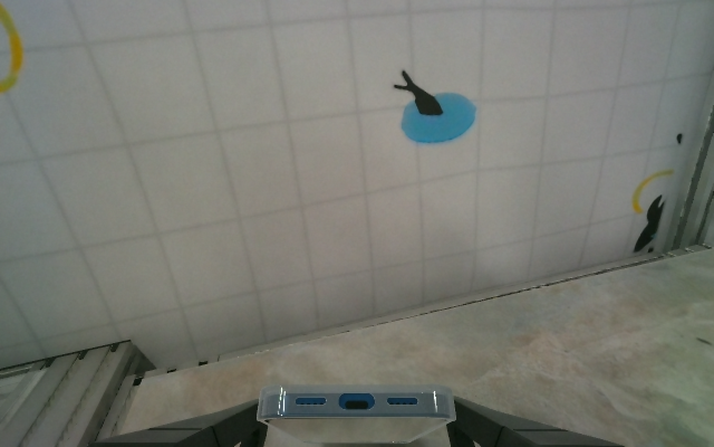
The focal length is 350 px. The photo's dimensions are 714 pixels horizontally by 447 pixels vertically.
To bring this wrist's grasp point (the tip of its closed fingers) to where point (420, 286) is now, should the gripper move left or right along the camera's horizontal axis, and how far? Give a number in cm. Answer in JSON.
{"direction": "right", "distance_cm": 8.0}

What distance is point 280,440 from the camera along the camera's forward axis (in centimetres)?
26.1

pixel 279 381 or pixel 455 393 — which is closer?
pixel 455 393

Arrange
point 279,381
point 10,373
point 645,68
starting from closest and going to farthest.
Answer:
1. point 279,381
2. point 10,373
3. point 645,68

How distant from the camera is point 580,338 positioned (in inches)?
12.81

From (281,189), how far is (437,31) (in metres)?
0.216

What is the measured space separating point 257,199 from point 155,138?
0.339 ft

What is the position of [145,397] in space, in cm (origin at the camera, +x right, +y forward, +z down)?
(-18.5, 30.9, 15.2)

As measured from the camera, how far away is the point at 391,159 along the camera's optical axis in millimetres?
377

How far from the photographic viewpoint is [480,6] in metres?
0.342

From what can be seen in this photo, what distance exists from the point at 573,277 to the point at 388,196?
25.2cm

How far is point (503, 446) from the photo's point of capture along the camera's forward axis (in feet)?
0.311

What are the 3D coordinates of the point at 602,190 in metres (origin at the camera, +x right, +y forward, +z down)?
(0.323, 0.464, -0.043)

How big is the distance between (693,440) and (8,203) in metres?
0.554

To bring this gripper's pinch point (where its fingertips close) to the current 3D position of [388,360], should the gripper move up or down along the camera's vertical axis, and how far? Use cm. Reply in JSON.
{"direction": "down", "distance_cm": 4.6}

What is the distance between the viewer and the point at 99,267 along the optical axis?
0.344 meters

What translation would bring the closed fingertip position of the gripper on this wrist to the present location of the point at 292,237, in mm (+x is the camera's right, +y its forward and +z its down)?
(-69, 233, -64)

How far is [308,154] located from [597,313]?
330mm

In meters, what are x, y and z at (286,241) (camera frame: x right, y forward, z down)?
(-0.077, 0.382, 0.020)

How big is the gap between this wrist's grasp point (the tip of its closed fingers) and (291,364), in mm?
196

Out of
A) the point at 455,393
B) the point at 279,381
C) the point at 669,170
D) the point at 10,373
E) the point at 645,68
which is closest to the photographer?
the point at 455,393

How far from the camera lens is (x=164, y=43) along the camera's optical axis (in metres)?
0.292

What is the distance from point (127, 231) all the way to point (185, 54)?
173 millimetres

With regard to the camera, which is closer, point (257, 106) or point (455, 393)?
point (455, 393)

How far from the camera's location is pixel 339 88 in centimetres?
33.8

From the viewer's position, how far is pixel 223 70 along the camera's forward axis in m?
0.309
